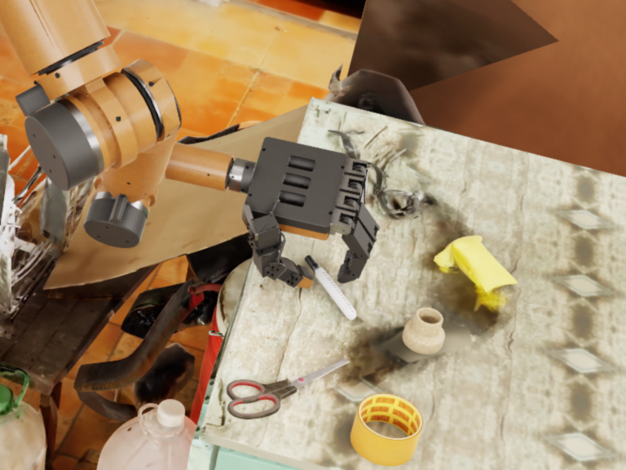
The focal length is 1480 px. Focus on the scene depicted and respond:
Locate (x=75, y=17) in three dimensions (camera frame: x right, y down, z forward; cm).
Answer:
(-26.9, -24.6, 166.9)

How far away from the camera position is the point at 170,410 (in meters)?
2.289

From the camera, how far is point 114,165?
173.6 cm

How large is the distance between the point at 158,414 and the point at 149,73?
0.737 metres

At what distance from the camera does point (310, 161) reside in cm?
201.3

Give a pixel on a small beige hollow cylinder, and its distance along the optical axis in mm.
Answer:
(416, 331), 1985 mm

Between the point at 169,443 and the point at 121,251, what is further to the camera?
the point at 121,251

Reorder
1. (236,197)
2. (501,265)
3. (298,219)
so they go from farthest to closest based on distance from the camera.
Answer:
(236,197) > (501,265) > (298,219)

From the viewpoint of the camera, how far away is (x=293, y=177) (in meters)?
1.998

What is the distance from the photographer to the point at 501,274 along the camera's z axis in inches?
83.97

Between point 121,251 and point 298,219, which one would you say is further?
point 121,251

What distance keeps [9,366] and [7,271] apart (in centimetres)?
16.1

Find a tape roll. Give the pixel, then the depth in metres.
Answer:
(370, 410), 1.847 metres

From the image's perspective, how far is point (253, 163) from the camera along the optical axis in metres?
1.995

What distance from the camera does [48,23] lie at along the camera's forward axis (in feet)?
5.443

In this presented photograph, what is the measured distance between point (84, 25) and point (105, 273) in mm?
903

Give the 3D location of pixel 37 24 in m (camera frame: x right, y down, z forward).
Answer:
(-0.310, -0.237, 1.659)

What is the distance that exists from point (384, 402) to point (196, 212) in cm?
84.2

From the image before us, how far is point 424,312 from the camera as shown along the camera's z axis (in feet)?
6.562
